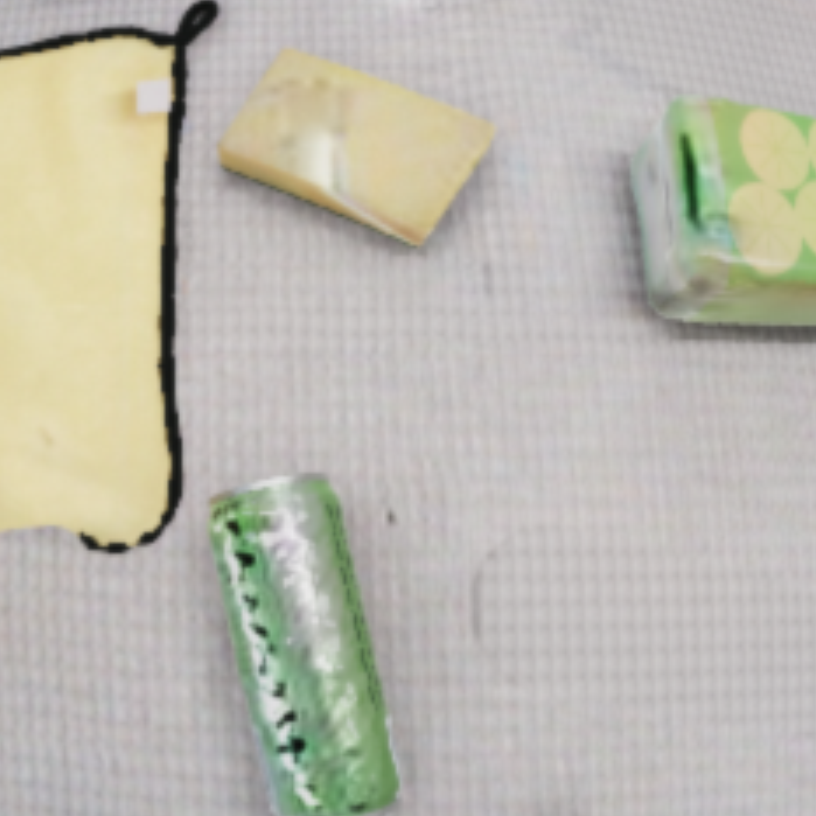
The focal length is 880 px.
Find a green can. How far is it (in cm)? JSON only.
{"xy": [323, 691], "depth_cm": 33.4}
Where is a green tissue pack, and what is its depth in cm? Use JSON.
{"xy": [789, 197], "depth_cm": 34.9}
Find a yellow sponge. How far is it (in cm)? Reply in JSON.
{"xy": [358, 173], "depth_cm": 38.6}
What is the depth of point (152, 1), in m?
0.43
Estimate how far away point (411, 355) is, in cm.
40.5
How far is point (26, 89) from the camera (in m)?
0.42
